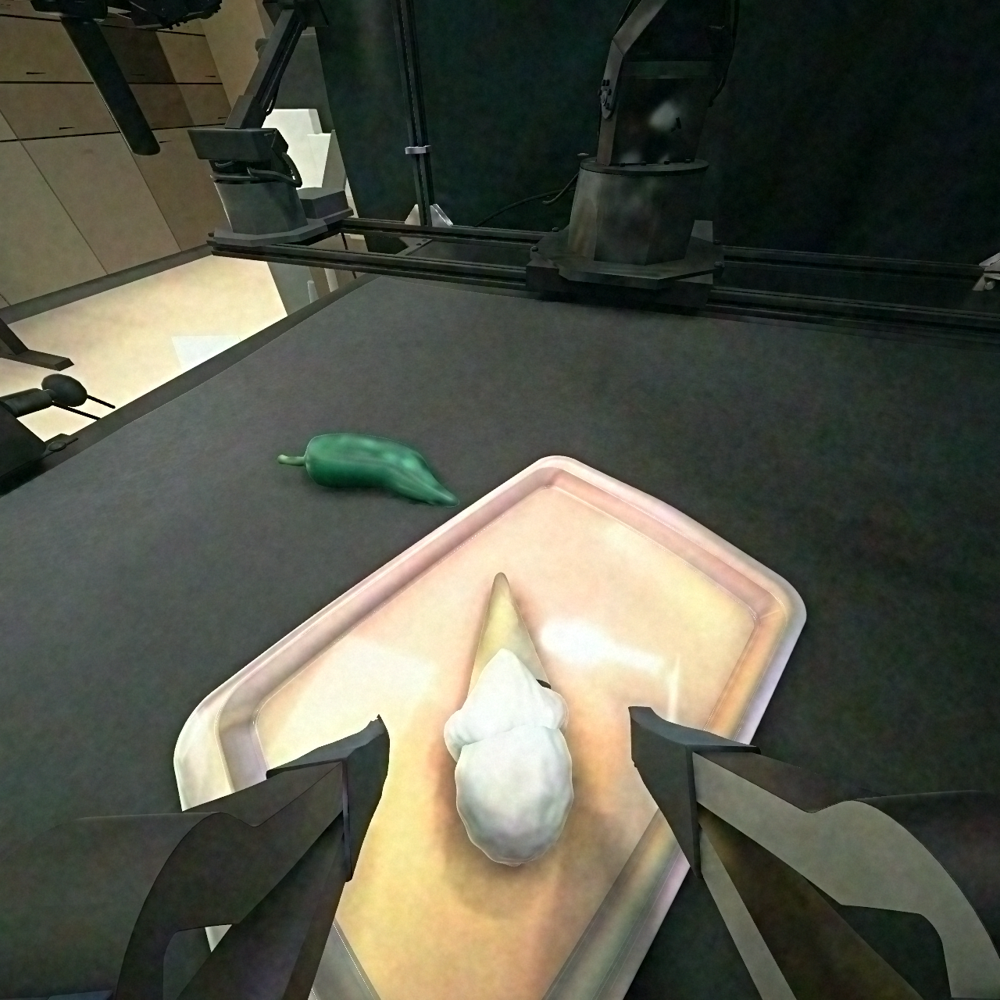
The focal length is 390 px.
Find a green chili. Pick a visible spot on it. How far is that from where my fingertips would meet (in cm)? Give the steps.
Where the fingertips would meet: pixel (511, 749), depth ≈ 11.2 cm
Green chili: pixel (408, 466), depth ≈ 22.5 cm
Forward = object depth - fingertip depth = 22.5 - 11.2 = 11.3 cm
Right of the fingertips ≈ -5.6 cm
Down from the fingertips ≈ -9.0 cm
Total distance = sqrt(forward^2 + right^2 + down^2) = sqrt(11.3^2 + (-5.6)^2 + (-9.0)^2) = 15.5 cm
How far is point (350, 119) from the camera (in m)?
0.639
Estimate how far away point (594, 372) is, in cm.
33.1
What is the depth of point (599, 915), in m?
0.113
